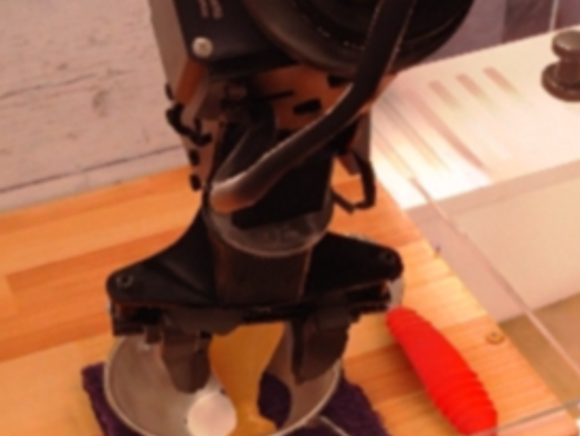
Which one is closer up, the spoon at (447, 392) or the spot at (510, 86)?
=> Of the two, the spoon at (447, 392) and the spot at (510, 86), the one nearest the camera is the spoon at (447, 392).
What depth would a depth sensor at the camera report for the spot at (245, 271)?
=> The distance between the lens and the spot at (245, 271) is 37.4 cm.
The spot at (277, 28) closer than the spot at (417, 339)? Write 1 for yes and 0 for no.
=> 1
